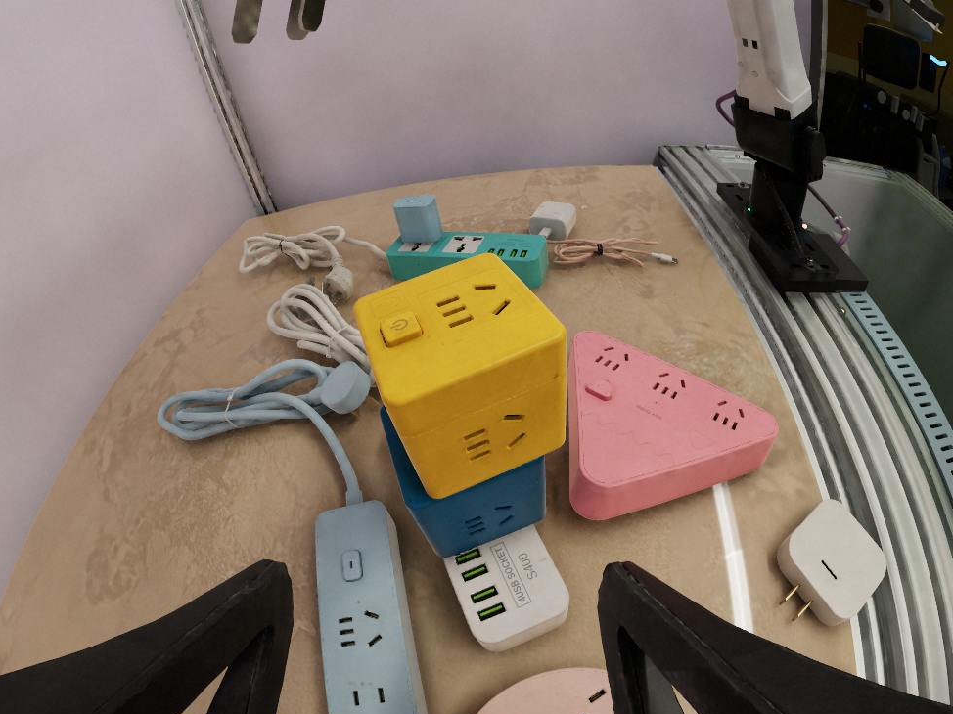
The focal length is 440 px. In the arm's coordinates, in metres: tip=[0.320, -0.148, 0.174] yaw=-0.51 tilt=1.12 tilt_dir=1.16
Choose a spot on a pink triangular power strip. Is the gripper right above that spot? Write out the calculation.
Pink triangular power strip: at (620, 447)
Spot straight below the gripper: (503, 662)
Gap right in the image ≈ 0.071 m
Gap up in the image ≈ 0.095 m
Image right, in the arm's axes = (cos(yaw), sin(yaw)) = (cos(-0.51), sin(-0.51)) = (0.873, -0.488)
Image up, in the arm's axes = (-sin(yaw), cos(yaw)) = (0.488, 0.873)
Move = gap right × image right + gap up × image up = 0.071 × (0.873, -0.488) + 0.095 × (0.488, 0.873) = (0.108, 0.048) m
Target = tip + move = (0.320, -0.148) + (0.108, 0.048) = (0.428, -0.100) m
Distance to move = √(0.108² + 0.048²) = 0.118 m
Lined up (within 0.02 m)? 0.118 ≥ 0.02, so no
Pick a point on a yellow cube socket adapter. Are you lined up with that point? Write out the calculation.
Yellow cube socket adapter: at (438, 384)
Spot straight below the gripper: (503, 662)
Gap right in the image ≈ -0.001 m
Gap up in the image ≈ 0.058 m
Image right, in the arm's axes = (cos(yaw), sin(yaw)) = (cos(-0.51), sin(-0.51)) = (0.873, -0.488)
Image up, in the arm's axes = (-sin(yaw), cos(yaw)) = (0.488, 0.873)
Move = gap right × image right + gap up × image up = -0.001 × (0.873, -0.488) + 0.058 × (0.488, 0.873) = (0.027, 0.051) m
Target = tip + move = (0.320, -0.148) + (0.027, 0.051) = (0.347, -0.097) m
Distance to move = √(0.027² + 0.051²) = 0.058 m
Lined up (within 0.02 m)? 0.058 ≥ 0.02, so no
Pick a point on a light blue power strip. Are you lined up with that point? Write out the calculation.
Light blue power strip: at (359, 691)
Spot straight below the gripper: (503, 662)
Gap right in the image ≈ -0.065 m
Gap up in the image ≈ -0.019 m
Image right, in the arm's axes = (cos(yaw), sin(yaw)) = (cos(-0.51), sin(-0.51)) = (0.873, -0.488)
Image up, in the arm's axes = (-sin(yaw), cos(yaw)) = (0.488, 0.873)
Move = gap right × image right + gap up × image up = -0.065 × (0.873, -0.488) + (-0.019) × (0.488, 0.873) = (-0.066, 0.015) m
Target = tip + move = (0.320, -0.148) + (-0.066, 0.015) = (0.254, -0.133) m
Distance to move = √((-0.066)² + 0.015²) = 0.068 m
Lined up (within 0.02 m)? 0.068 ≥ 0.02, so no
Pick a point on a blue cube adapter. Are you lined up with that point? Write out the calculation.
Blue cube adapter: at (515, 505)
Spot straight below the gripper: (503, 662)
Gap right in the image ≈ 0.013 m
Gap up in the image ≈ 0.062 m
Image right, in the arm's axes = (cos(yaw), sin(yaw)) = (cos(-0.51), sin(-0.51)) = (0.873, -0.488)
Image up, in the arm's axes = (-sin(yaw), cos(yaw)) = (0.488, 0.873)
Move = gap right × image right + gap up × image up = 0.013 × (0.873, -0.488) + 0.062 × (0.488, 0.873) = (0.042, 0.048) m
Target = tip + move = (0.320, -0.148) + (0.042, 0.048) = (0.362, -0.100) m
Distance to move = √(0.042² + 0.048²) = 0.064 m
Lined up (within 0.02 m)? 0.064 ≥ 0.02, so no
